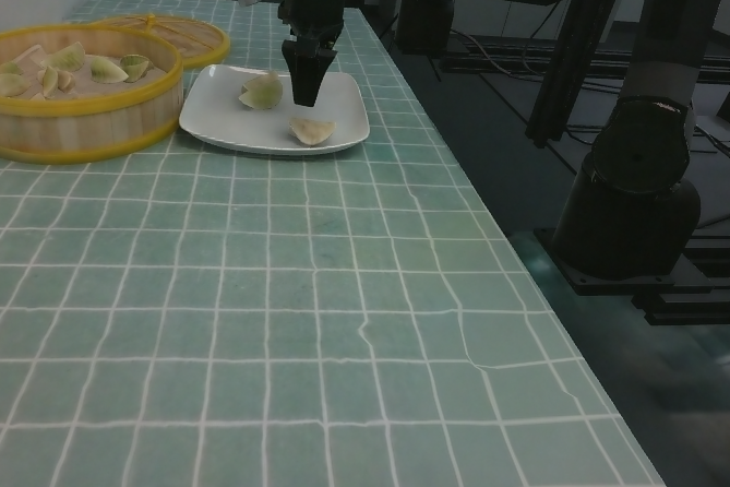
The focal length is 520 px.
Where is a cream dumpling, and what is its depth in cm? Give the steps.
Position in the image: (297, 126)
Opposite edges: (288, 129), (331, 134)
Size in pixels = √((331 - 288)² + (134 - 129)²) = 43 px
Physical size ≈ 5.5 cm
Depth = focal length · physical size / size in pixels = 520 · 5.5 / 43 = 66.5 cm
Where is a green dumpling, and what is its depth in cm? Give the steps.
Position in the image: (266, 101)
Opposite edges: (246, 105), (283, 89)
Size in pixels = √((283 - 246)² + (105 - 89)²) = 40 px
Physical size ≈ 5.4 cm
Depth = focal length · physical size / size in pixels = 520 · 5.4 / 40 = 70.2 cm
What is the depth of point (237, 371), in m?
0.36
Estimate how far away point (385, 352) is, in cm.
38.6
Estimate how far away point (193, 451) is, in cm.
31.1
